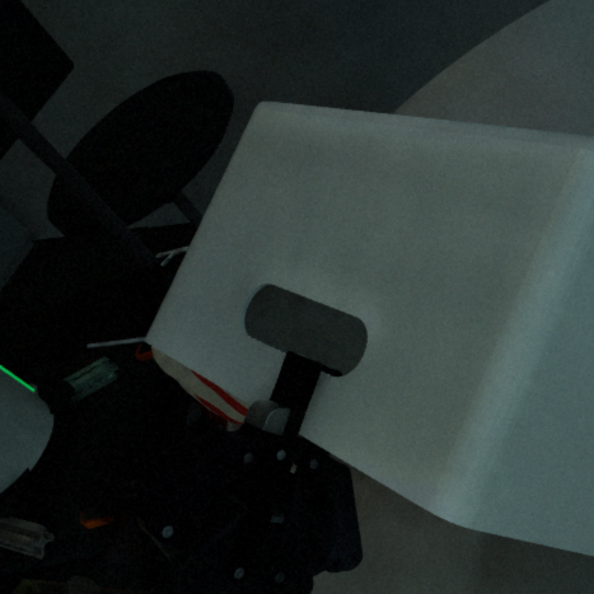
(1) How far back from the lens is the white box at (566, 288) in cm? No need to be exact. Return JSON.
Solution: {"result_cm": 37}
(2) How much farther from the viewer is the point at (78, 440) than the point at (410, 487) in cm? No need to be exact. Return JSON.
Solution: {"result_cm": 70}
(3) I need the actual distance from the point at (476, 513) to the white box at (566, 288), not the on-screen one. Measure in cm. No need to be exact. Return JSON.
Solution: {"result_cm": 10}
